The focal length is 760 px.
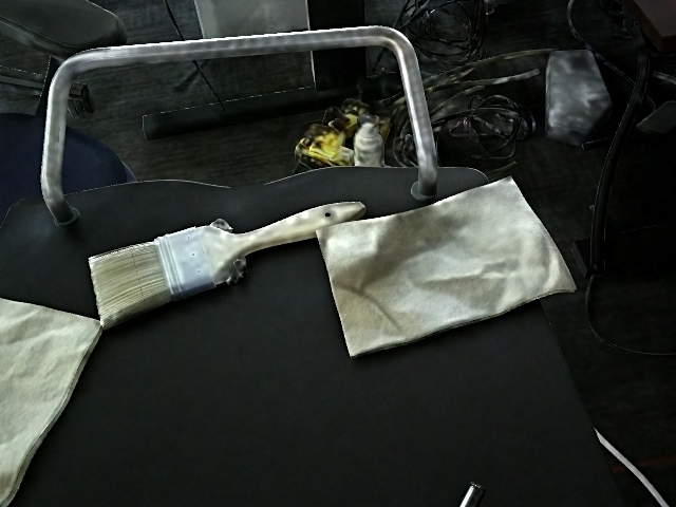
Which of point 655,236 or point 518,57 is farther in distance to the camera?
point 518,57

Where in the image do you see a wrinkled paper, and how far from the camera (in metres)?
(396, 265), 0.548 metres

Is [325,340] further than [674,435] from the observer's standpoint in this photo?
No

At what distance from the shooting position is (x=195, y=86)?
5.857 ft

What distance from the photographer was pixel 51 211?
1.935 ft

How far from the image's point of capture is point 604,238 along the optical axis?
4.557 feet

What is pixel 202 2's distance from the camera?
176.0cm

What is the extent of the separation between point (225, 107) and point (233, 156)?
0.417 feet

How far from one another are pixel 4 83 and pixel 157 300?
1366mm

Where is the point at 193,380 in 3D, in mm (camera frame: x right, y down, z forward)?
(-96, 85, 508)

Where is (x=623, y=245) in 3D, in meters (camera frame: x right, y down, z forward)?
(0.516, -0.014, 1.378)

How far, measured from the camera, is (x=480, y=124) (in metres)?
1.641

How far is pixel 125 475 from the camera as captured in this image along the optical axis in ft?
1.544

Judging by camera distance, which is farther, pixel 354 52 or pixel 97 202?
pixel 354 52

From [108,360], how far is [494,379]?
261mm

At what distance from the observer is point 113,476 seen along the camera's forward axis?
1.544ft

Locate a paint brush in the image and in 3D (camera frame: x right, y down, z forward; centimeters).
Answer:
[214, 256], at (-9.0, 0.2, 55.7)

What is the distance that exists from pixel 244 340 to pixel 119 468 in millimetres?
114

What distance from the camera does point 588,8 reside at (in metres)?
1.863
